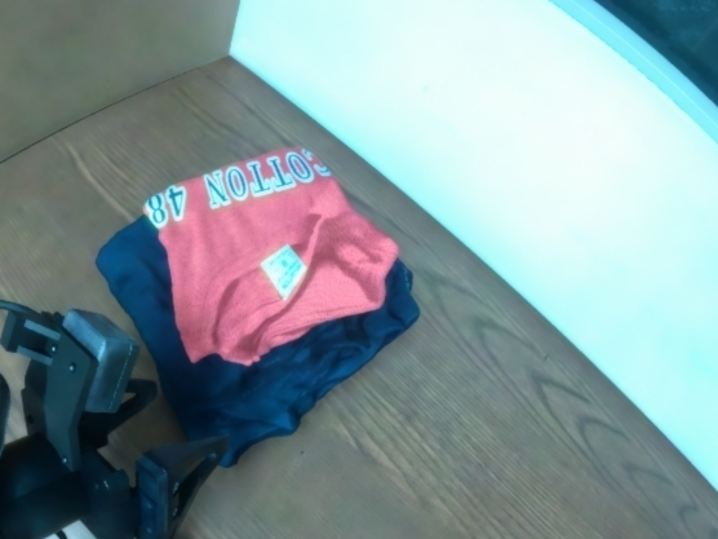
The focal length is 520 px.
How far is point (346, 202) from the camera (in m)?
0.50
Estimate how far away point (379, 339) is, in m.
0.56
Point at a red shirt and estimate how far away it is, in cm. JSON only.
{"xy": [225, 243], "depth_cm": 47.1}
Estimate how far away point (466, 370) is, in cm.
64.0
